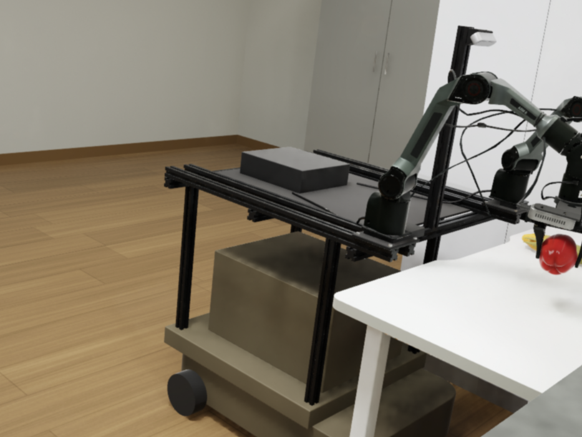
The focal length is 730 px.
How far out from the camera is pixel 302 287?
2.123 m

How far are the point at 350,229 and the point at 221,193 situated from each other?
41.3 centimetres

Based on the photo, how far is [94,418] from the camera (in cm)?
229.5

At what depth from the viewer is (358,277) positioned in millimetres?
2254

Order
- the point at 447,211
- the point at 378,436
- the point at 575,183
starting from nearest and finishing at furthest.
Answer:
the point at 575,183
the point at 378,436
the point at 447,211

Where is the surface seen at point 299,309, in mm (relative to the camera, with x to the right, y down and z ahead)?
(24, 265, 2125)

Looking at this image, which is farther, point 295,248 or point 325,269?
point 295,248

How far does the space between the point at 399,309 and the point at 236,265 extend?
0.886m

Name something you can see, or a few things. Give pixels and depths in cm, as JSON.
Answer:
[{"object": "dark box", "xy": [279, 168], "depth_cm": 220.7}, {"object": "red bell pepper", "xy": [561, 256], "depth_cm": 150.5}]

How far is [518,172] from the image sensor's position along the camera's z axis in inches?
83.49

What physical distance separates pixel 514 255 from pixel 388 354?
1.999 ft

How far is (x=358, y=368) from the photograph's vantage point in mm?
2223

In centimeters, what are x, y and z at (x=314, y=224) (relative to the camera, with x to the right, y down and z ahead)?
(5.9, 1.5, 183.0)

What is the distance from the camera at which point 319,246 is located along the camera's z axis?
249.7 centimetres

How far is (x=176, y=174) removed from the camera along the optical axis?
7.142 feet

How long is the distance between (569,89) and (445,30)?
49.9 cm

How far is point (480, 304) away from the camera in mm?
1561

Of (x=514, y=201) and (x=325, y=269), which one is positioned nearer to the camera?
(x=325, y=269)
